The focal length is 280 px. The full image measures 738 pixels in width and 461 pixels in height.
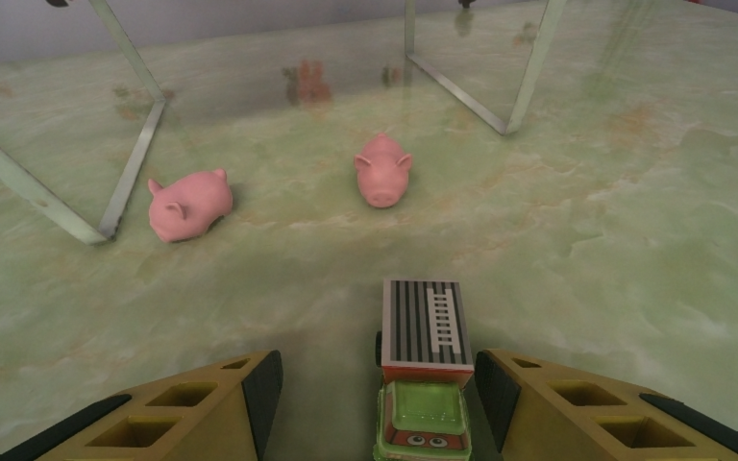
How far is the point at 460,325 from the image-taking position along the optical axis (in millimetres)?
84

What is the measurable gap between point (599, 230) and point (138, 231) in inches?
10.45

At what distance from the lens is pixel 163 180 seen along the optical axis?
0.204 m

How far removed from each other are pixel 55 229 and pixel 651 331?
324mm

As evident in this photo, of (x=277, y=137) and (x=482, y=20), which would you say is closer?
(x=277, y=137)

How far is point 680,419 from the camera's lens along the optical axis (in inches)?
1.95

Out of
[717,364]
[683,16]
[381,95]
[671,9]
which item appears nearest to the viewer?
[717,364]

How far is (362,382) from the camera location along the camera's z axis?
0.108 m

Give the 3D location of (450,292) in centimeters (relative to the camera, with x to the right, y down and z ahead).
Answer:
(2.7, 2.0, 9.1)

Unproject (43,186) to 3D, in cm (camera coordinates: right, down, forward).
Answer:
(-15.5, -2.1, 13.3)

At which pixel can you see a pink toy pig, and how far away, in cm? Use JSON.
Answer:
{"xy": [200, 206], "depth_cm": 15.4}

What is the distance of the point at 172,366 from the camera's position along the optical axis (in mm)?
117

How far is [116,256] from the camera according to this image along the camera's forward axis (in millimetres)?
158

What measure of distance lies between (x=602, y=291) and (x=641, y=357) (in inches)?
1.12

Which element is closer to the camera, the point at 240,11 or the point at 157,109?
the point at 157,109

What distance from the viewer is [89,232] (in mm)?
155

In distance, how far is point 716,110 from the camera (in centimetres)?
21.7

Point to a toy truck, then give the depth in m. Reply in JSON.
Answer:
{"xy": [418, 372], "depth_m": 0.078}

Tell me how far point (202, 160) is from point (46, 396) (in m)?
0.160
